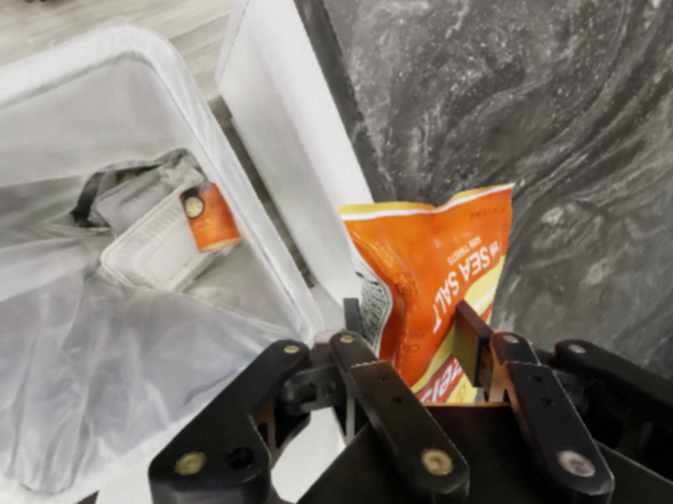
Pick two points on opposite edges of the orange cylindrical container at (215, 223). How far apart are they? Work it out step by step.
Physical span: about 12.2 cm
Edges: (198, 185), (221, 248)
Apparent span = sqrt((221 - 198)^2 + (248 - 185)^2) = 67 px
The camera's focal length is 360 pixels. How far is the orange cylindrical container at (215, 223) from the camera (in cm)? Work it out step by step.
Depth = focal length * physical span / apparent span = 360 * 12.2 / 67 = 65.6 cm
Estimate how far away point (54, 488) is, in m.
0.381
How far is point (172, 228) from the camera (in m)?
0.668
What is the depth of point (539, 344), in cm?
33.6
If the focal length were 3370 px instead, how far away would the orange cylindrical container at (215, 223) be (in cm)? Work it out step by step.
Depth = focal length * physical span / apparent span = 3370 * 12.2 / 67 = 613.6 cm
